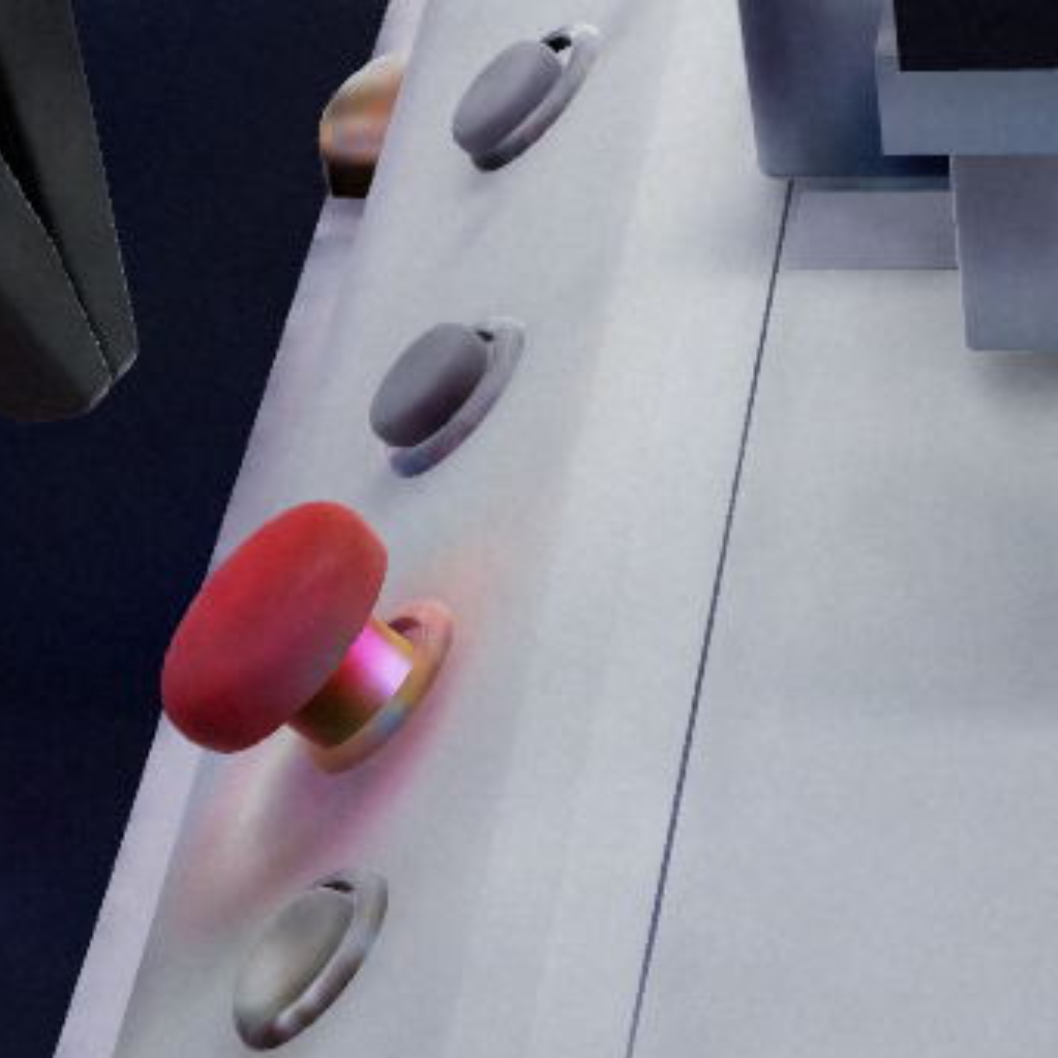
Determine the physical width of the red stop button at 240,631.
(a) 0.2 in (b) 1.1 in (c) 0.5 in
(b)
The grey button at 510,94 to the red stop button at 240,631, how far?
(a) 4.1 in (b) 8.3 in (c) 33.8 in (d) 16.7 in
(a)
